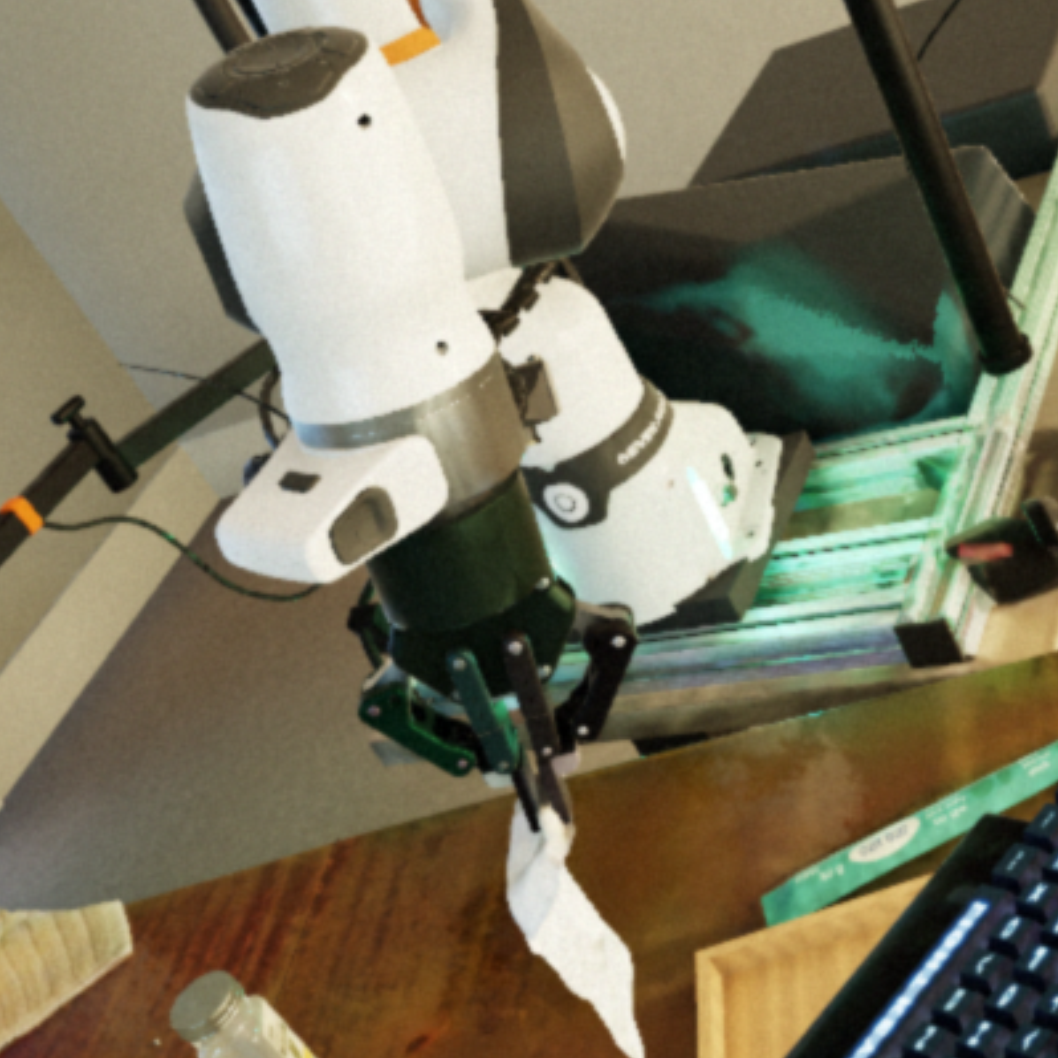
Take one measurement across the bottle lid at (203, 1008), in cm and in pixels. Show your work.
Real span ≈ 4.3 cm
Edges: (179, 1033), (234, 978)
Span in the image = √((234 - 179)² + (1033 - 978)²) = 78 px
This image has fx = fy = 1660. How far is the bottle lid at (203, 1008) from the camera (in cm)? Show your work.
Distance = focal length × real span / span in the image = 1660 × 4.3 / 78 = 91.5 cm
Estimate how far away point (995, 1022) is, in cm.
54.3
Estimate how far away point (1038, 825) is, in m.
0.60
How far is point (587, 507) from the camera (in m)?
1.17
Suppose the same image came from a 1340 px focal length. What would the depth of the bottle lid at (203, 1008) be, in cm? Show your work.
Distance = focal length × real span / span in the image = 1340 × 4.3 / 78 = 73.9 cm
